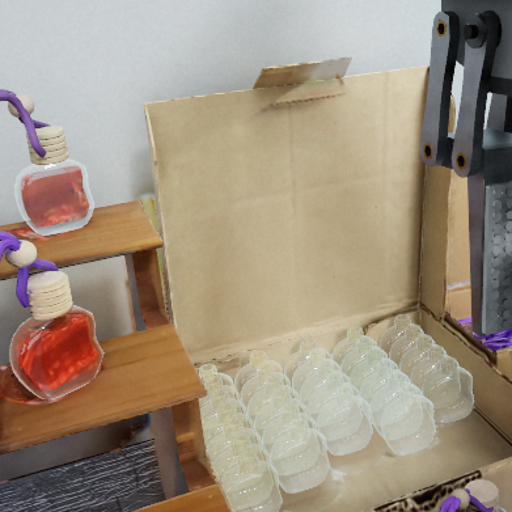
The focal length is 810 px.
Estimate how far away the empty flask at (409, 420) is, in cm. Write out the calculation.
Physical size ≈ 4.2 cm
Edges: (387, 443), (430, 400)
Apparent size = √((430 − 387)² + (443 − 400)²) = 61 px
Depth = focal length × physical size / apparent size = 810 × 4.2 / 61 = 55.8 cm
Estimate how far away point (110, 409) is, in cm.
36.4
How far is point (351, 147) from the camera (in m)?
0.579
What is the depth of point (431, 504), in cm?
46.3
